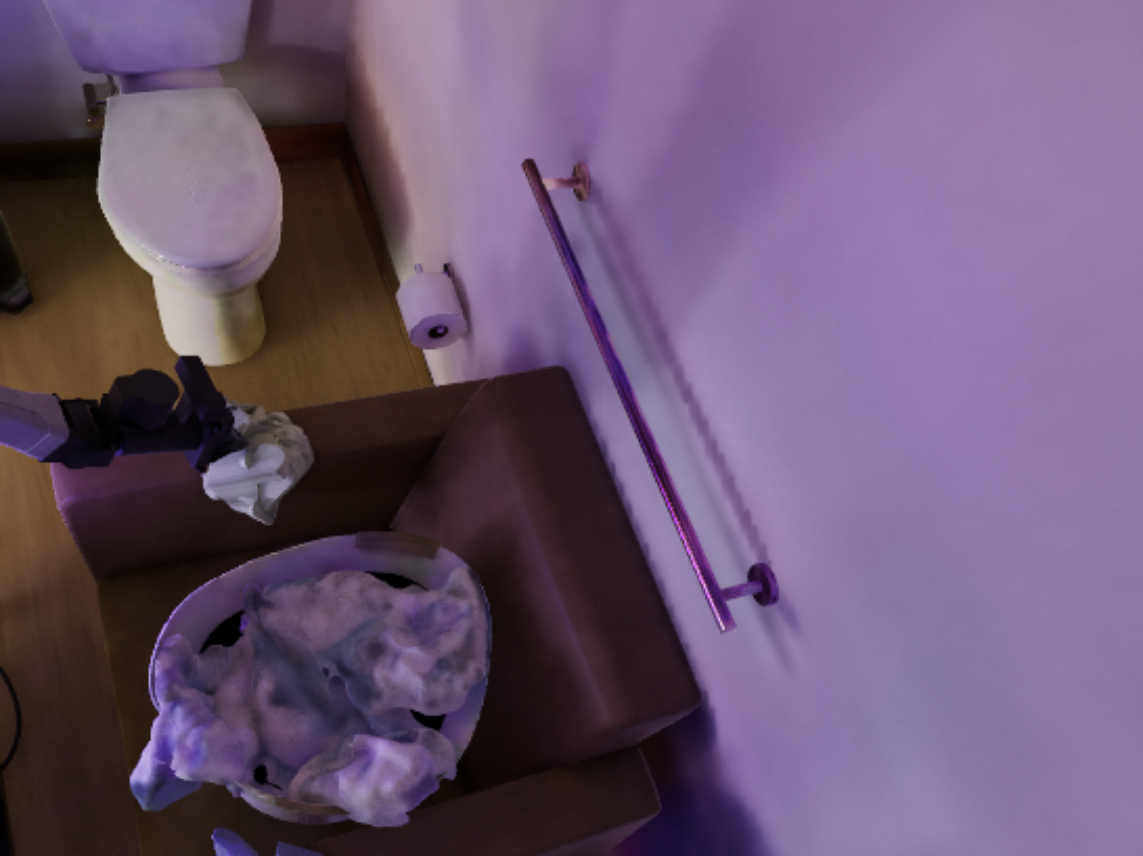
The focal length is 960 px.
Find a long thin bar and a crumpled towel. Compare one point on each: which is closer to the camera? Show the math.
Long thin bar: pixel (758, 576), depth ≈ 107.4 cm
Crumpled towel: pixel (352, 748), depth ≈ 118.4 cm
Comparison: 107.4 < 118.4
Answer: long thin bar
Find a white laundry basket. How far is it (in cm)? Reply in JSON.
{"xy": [369, 549], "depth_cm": 136.5}
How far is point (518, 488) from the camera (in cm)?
138.3
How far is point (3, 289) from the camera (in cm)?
222.7
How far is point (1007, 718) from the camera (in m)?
0.78
